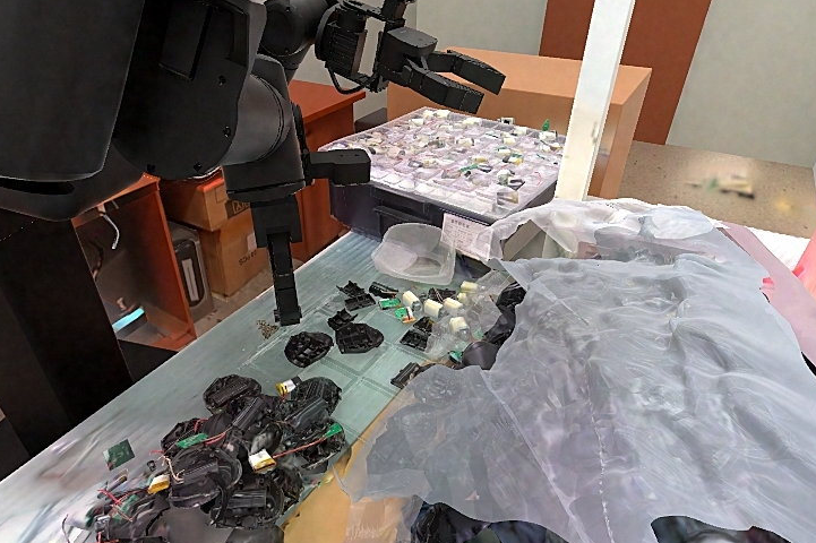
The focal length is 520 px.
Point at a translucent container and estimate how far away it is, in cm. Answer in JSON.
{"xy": [397, 258], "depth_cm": 79.4}
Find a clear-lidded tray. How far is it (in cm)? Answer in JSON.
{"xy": [470, 153], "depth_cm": 91.2}
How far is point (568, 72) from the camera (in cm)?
180.0
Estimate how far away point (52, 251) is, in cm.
80.6
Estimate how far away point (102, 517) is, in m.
0.475
